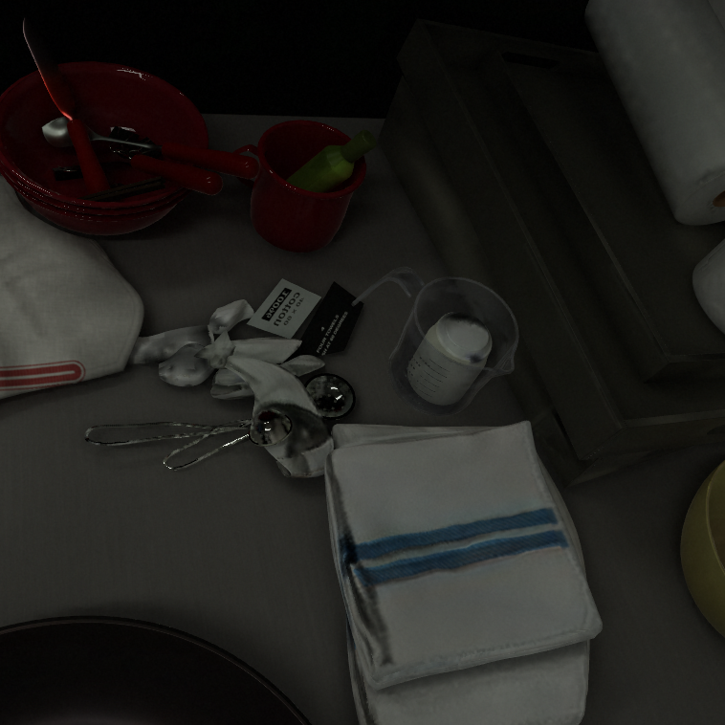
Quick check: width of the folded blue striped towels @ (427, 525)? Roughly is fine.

~15 centimeters

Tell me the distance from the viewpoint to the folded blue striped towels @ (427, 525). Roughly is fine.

~51 centimeters

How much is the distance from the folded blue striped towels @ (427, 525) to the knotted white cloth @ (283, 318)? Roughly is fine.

~21 centimeters

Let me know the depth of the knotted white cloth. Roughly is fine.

~64 centimeters

